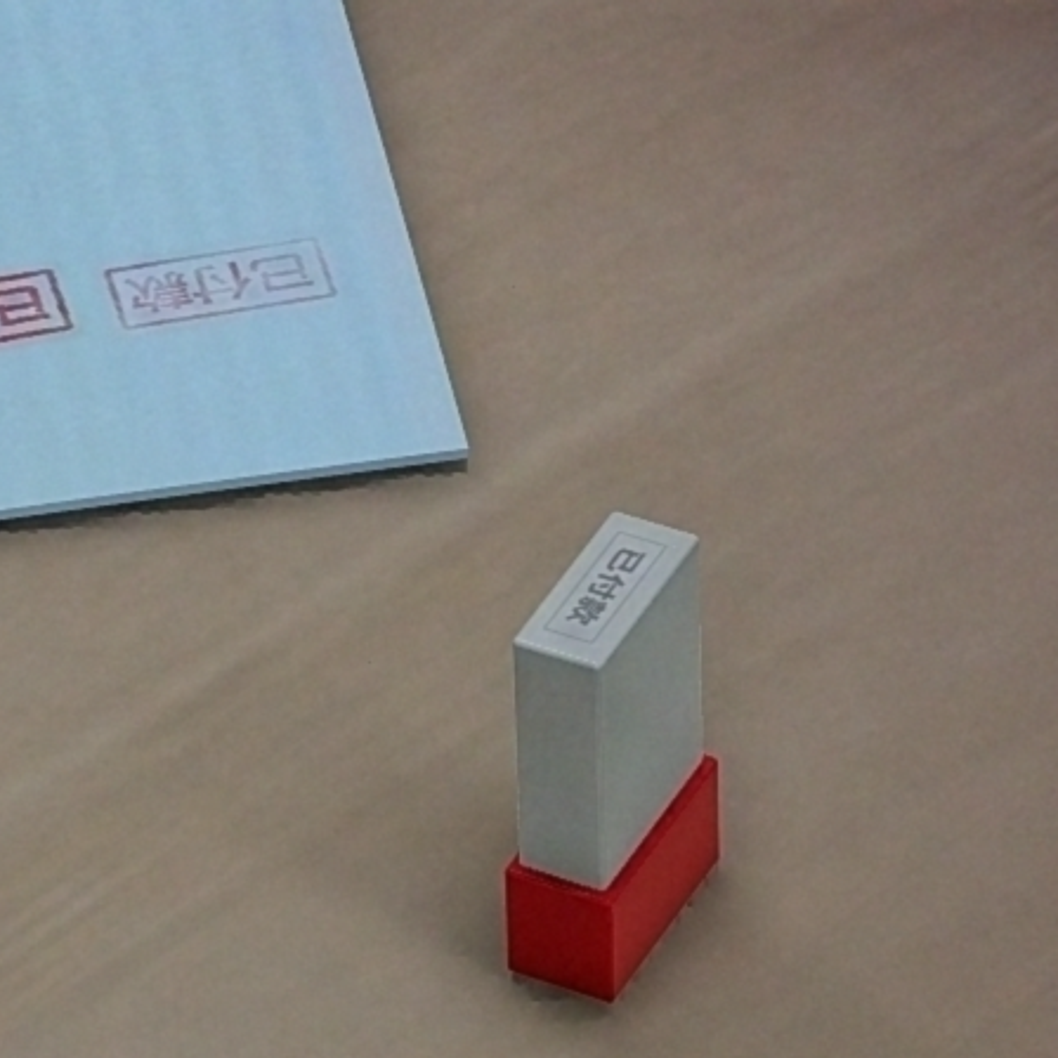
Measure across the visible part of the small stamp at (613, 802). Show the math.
Physical size: about 7.5 cm
Opposite edges: (606, 1001), (625, 515)
Size in the image = sqrt((625 - 606)^2 + (1001 - 515)^2) = 486 px
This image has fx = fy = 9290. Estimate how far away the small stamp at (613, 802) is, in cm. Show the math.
Distance from the camera = focal length * physical size / size in the image = 9290 * 7.5 / 486 = 143.4 cm
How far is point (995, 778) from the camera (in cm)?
145.5
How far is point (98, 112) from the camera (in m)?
1.595
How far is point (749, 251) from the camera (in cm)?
156.1
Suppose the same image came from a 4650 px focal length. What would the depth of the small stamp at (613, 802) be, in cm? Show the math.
Distance from the camera = focal length * physical size / size in the image = 4650 * 7.5 / 486 = 71.8 cm
